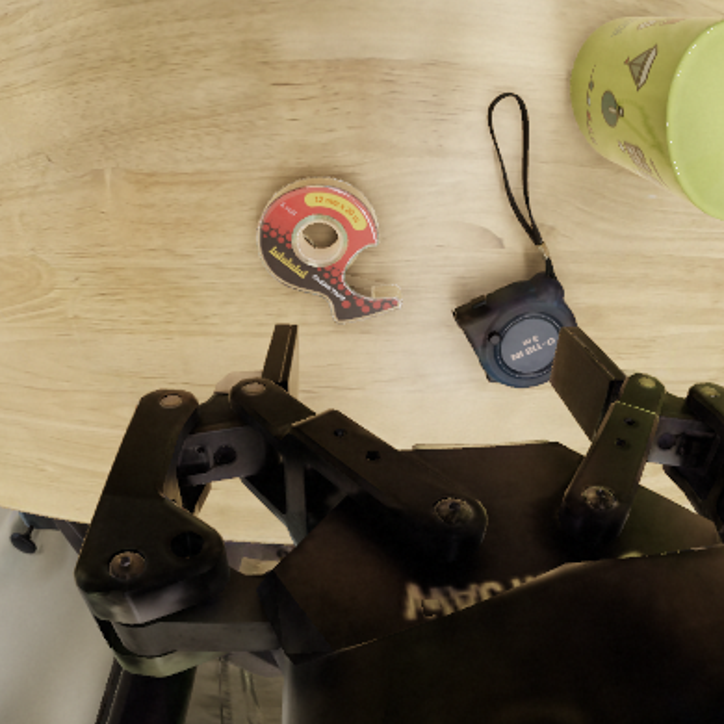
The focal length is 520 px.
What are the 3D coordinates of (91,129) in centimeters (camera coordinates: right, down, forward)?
(-14.9, -12.6, 23.6)

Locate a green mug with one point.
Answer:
[665,90]

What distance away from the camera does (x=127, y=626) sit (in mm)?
67

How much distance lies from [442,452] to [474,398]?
248 millimetres

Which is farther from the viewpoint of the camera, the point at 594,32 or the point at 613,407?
the point at 594,32

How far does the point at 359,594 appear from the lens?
0.228ft

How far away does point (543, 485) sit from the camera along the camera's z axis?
0.091m

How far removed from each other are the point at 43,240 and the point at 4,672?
145.0 cm

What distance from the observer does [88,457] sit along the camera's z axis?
1.238 feet

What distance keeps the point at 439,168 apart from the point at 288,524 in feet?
0.681

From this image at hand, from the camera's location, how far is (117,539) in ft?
0.236

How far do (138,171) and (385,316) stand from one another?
0.166 metres

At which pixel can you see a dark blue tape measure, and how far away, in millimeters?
(522, 327), 274 millimeters

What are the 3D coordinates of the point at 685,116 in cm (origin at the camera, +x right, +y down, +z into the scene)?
(12.3, -8.8, 15.1)

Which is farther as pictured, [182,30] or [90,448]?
[90,448]

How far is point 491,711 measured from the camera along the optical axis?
0.116ft

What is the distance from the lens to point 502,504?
0.285 ft

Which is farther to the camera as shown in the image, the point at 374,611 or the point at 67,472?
the point at 67,472

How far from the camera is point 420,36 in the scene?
0.216 metres
